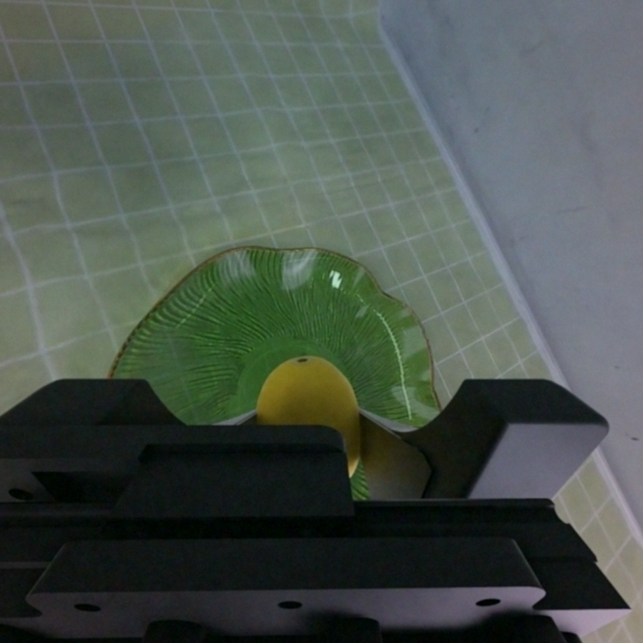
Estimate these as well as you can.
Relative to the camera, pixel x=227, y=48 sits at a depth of 21.1 centimetres.
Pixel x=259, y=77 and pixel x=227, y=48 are 4.4 centimetres apart.
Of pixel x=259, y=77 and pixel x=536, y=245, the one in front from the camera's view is pixel x=259, y=77.
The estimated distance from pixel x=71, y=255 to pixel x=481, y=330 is 38.7 centimetres.
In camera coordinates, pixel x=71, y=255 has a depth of 15.9 centimetres.
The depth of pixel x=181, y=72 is 19.6 centimetres.
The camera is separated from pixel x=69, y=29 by 17.1 centimetres.
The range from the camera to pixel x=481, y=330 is 26.2 centimetres.
